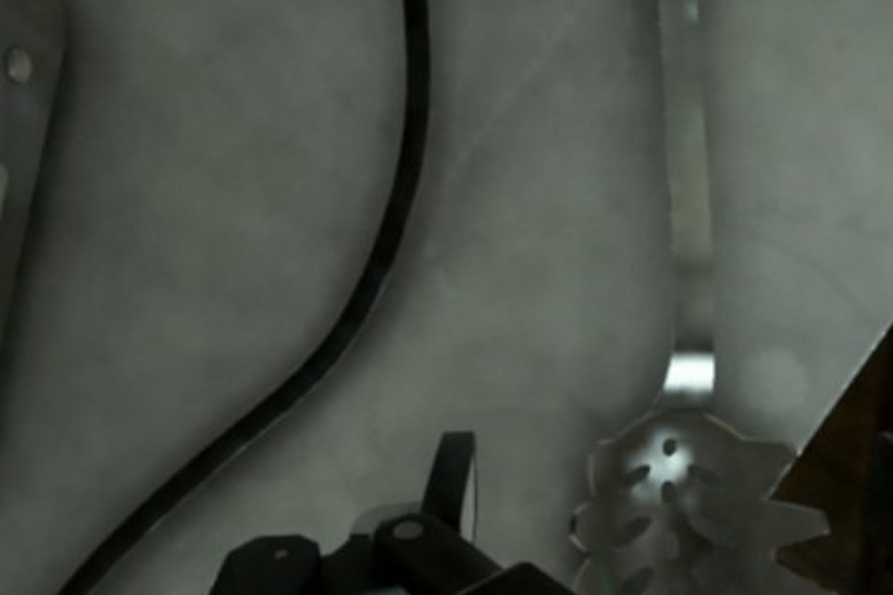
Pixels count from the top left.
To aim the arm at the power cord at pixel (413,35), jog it 6.0 cm left and 9.3 cm up.
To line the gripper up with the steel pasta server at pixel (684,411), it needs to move 0.9 cm right.
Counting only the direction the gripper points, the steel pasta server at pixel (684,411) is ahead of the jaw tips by 1.5 cm.
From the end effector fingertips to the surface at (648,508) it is 3.3 cm.
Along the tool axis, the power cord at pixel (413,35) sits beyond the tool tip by 4.9 cm.
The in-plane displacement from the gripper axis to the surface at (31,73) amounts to 16.3 cm left and 8.4 cm up.
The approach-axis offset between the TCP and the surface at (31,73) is 5.3 cm.
